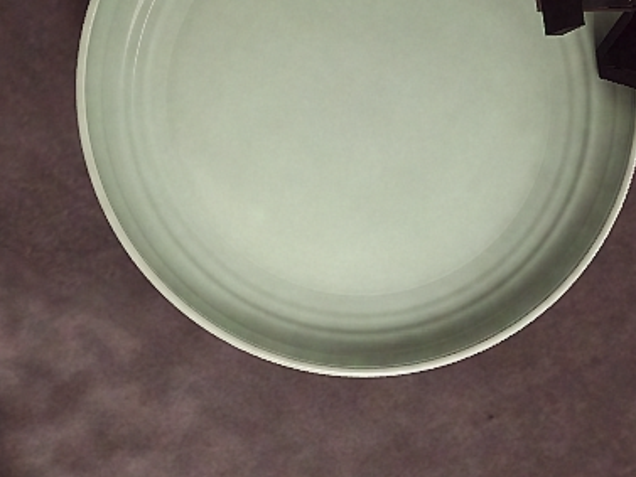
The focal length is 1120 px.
* **range to the green plate at (250,154):** 414 millimetres
* **further back: the spot at pixel (196,80) or the spot at pixel (596,364):** The spot at pixel (596,364)
* **more distant of the spot at pixel (294,172) / the spot at pixel (68,120):** The spot at pixel (68,120)
* **the spot at pixel (242,100) z distance from camera:** 415 millimetres
* **the spot at pixel (314,459) depth from viewpoint:** 483 millimetres
* **dist the spot at pixel (596,364) to the spot at pixel (294,172):** 175 millimetres
